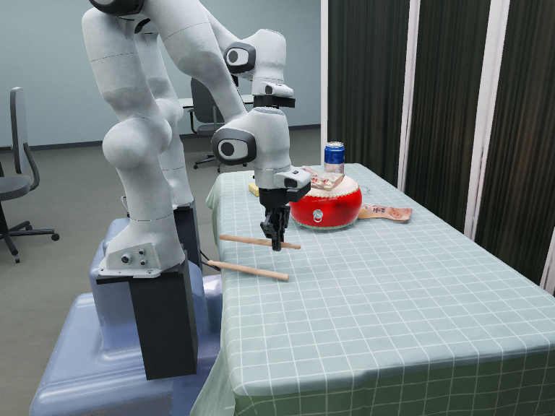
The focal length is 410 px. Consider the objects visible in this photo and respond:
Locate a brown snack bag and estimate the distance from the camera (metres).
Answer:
(387, 211), 1.362 metres

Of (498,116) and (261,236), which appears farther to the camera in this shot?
(498,116)

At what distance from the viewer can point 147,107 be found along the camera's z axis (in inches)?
39.15

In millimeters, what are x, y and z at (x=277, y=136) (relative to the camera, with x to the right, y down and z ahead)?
(-1, -158, 905)

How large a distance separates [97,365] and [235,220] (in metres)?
0.620

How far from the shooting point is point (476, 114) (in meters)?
1.609

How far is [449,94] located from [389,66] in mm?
379

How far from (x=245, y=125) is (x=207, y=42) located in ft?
0.614

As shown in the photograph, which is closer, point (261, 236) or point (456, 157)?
point (261, 236)

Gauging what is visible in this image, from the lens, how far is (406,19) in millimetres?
1909

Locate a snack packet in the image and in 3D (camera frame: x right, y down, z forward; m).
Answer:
(332,178), at (0.164, -0.088, 1.238)

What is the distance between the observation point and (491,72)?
60.72 inches

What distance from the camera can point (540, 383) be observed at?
2.602ft

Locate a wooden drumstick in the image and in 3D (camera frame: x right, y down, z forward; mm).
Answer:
[239, 240], at (-100, 84, 1081)

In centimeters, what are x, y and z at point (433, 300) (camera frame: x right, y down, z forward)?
(34.6, 20.6, 91.4)

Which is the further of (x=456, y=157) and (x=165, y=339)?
(x=456, y=157)

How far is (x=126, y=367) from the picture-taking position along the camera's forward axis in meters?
1.255

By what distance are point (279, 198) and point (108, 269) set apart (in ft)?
1.601

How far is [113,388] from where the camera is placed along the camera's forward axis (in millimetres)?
1173

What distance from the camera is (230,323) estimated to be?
2.842 feet
